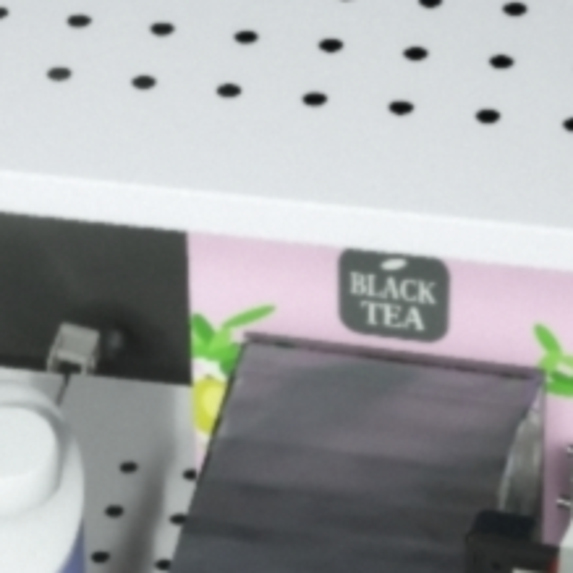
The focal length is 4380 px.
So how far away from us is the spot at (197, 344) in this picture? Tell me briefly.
Close to 168 cm.
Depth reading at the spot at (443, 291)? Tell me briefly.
Roughly 163 cm.
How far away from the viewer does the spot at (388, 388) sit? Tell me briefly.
Close to 164 cm.
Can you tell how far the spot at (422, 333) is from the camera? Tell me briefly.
The spot at (422, 333) sits about 165 cm away.
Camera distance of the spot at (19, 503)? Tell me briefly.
Its depth is about 148 cm.
